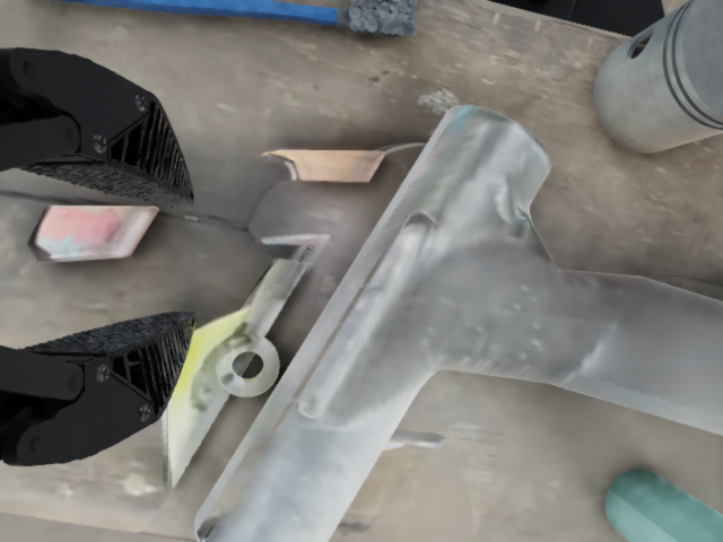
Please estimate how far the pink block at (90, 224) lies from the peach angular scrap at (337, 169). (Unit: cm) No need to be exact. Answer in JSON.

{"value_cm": 11}

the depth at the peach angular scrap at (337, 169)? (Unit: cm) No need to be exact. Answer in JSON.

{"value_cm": 23}

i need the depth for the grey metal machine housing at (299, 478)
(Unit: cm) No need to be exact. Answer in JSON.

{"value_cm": 18}

